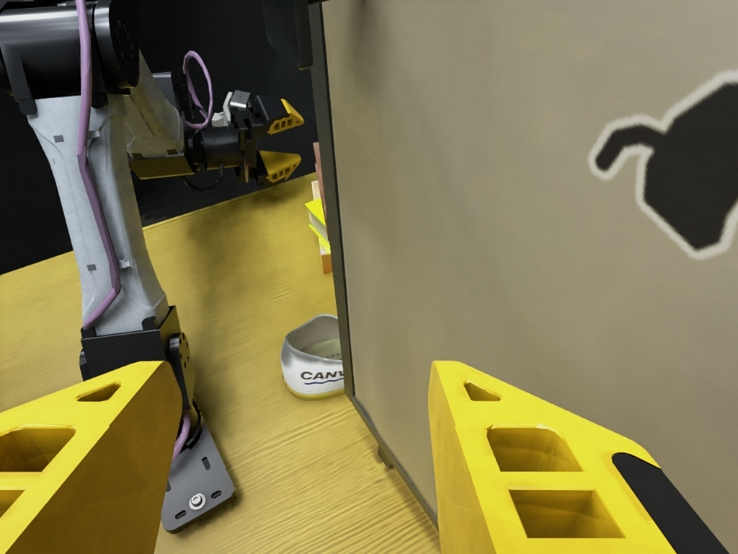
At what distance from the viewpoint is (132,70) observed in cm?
43.5

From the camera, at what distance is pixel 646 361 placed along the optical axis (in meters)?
0.150

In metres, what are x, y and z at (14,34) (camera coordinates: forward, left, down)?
(0.386, 0.256, -0.174)

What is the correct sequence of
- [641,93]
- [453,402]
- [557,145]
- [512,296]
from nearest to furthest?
[453,402] < [641,93] < [557,145] < [512,296]

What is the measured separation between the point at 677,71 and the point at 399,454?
1.139 feet

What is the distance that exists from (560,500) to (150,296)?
453mm

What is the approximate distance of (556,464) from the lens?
0.079 m

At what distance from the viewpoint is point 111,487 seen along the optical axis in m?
0.080

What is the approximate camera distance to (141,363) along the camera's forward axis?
0.096m

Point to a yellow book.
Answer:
(318, 226)

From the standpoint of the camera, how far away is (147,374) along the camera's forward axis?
0.093 m

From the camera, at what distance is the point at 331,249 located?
0.353m

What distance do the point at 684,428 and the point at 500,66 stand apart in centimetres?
11.4

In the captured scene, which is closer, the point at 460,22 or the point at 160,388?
the point at 160,388

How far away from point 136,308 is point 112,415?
1.341 feet

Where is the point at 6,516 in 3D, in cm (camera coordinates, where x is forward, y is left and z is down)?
(6.3, 4.2, 2.8)

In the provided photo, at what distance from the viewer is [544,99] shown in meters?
0.144

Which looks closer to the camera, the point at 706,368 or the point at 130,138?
the point at 706,368
